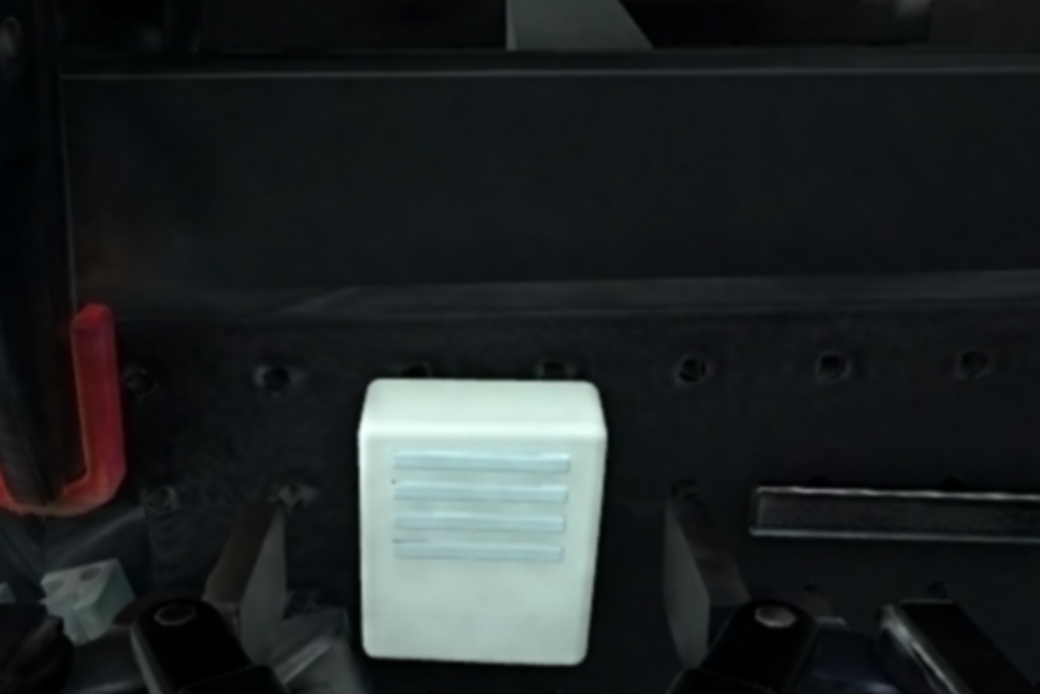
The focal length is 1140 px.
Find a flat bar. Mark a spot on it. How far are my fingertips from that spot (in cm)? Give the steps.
Where the fingertips would meet: pixel (473, 534), depth ≈ 20.5 cm
Flat bar: pixel (872, 501), depth ≈ 21.2 cm
Forward = object depth - fingertip depth = 21.2 - 20.5 = 0.7 cm
Right of the fingertips ≈ 7.5 cm
Down from the fingertips ≈ -0.5 cm
Distance = √(forward² + right² + down²) = √(0.7² + 7.5² + (-0.5)²) = 7.5 cm
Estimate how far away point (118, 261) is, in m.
0.214
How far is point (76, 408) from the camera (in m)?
0.205
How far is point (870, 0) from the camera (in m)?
0.868
